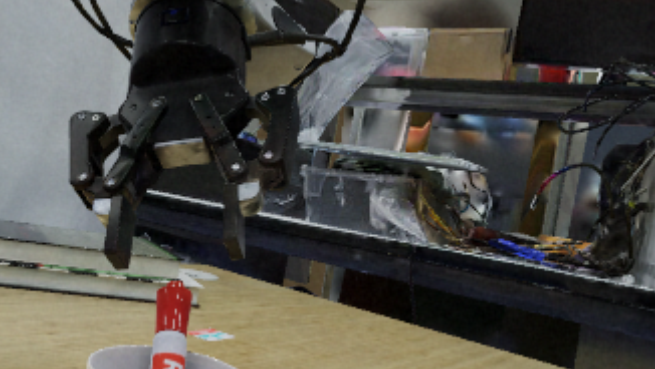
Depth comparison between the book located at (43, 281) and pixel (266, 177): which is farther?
the book located at (43, 281)
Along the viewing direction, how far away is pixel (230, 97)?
38.6 cm
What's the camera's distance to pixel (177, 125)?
37.7 cm
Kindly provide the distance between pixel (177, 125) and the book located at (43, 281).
49.4 cm
